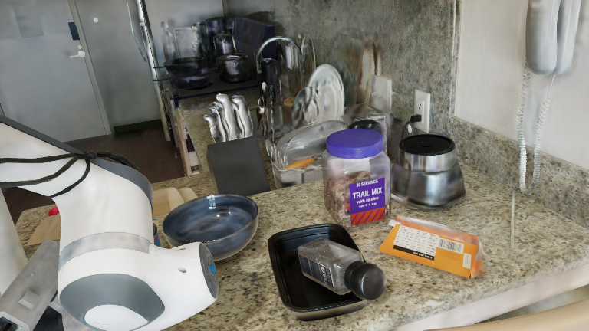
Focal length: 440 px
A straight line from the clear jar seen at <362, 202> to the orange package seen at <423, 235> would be 14 cm long.
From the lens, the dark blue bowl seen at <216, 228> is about 93 cm away.
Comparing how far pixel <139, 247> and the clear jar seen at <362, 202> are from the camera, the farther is the clear jar seen at <362, 202>.
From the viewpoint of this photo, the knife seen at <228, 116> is 118 cm away.
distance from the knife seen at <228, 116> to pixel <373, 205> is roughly 49 cm
